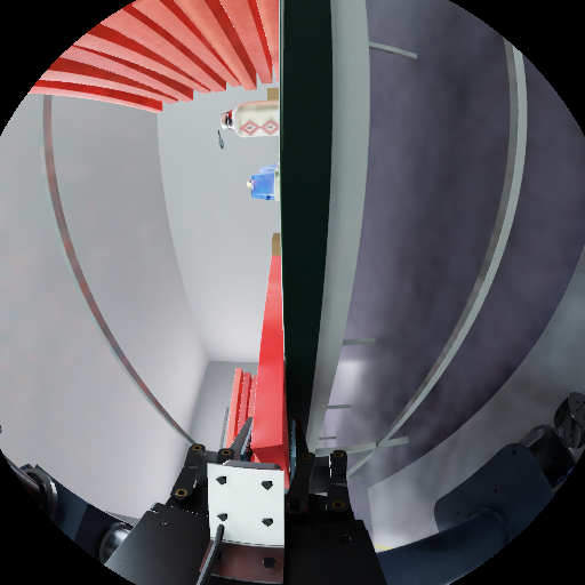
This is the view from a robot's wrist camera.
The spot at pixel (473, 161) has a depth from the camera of 0.613 meters.
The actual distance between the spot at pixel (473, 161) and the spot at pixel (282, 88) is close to 1.007 meters.
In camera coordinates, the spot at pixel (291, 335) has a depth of 0.176 meters.
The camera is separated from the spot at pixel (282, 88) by 0.084 meters.
